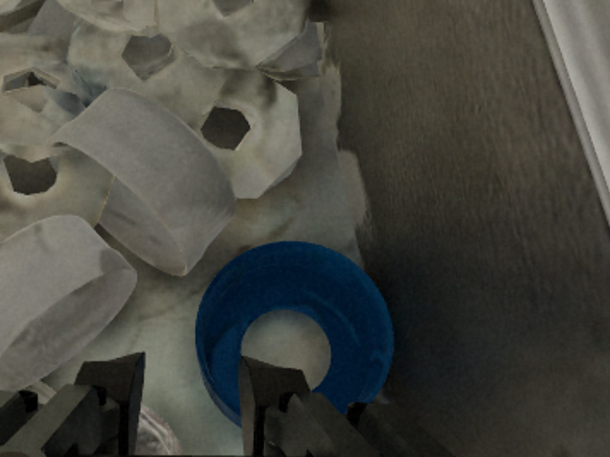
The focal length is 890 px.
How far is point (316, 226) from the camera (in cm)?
31.0
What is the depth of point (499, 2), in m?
0.155
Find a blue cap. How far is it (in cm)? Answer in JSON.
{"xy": [235, 296], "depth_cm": 29.8}
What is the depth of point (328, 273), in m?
0.287
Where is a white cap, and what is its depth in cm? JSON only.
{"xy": [141, 148], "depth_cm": 25.3}
